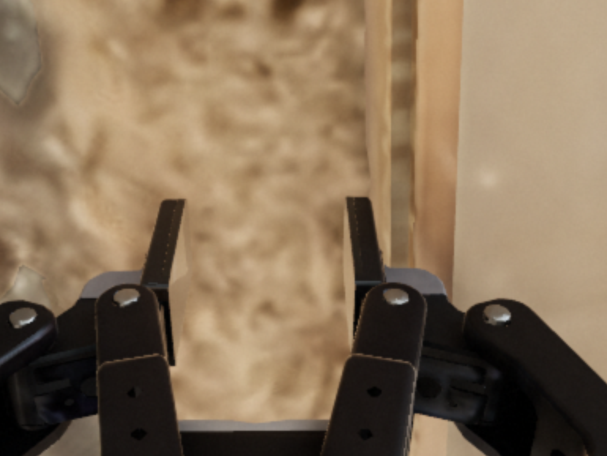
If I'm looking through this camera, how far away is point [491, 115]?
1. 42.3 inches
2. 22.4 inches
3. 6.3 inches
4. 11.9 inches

3.

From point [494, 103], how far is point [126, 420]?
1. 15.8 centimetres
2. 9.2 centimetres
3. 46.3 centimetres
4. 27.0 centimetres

2.

